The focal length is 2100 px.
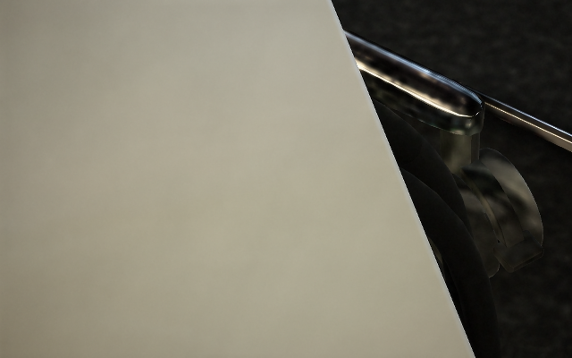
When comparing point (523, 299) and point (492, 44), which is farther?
point (492, 44)

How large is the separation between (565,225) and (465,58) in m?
0.148

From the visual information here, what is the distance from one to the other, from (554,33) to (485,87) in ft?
0.214

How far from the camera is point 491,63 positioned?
1.389 metres

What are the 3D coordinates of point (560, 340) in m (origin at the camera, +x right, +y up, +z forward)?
(0.164, -0.097, 1.259)

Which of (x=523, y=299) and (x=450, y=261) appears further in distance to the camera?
(x=523, y=299)

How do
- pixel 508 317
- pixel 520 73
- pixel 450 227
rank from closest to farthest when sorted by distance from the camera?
pixel 450 227
pixel 508 317
pixel 520 73

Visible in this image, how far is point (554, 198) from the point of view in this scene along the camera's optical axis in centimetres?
132.1

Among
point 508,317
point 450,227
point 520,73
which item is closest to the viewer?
point 450,227

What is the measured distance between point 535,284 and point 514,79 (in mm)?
161

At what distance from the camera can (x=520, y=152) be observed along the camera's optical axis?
1344 millimetres

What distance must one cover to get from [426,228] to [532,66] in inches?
34.71

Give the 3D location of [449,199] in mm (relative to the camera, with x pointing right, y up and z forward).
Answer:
(44, -5, 565)

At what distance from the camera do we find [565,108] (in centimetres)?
136.3

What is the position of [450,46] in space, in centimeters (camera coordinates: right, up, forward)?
(11.0, 8.8, 139.9)

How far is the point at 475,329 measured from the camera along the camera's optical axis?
1.894ft

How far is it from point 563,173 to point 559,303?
99 mm

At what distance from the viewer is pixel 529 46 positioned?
1.396 m

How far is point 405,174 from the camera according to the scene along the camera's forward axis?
0.493m

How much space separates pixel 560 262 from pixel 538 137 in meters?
0.098

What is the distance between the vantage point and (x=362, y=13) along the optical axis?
142.0 centimetres

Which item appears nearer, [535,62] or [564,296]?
[564,296]

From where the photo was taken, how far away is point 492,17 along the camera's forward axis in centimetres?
141.3
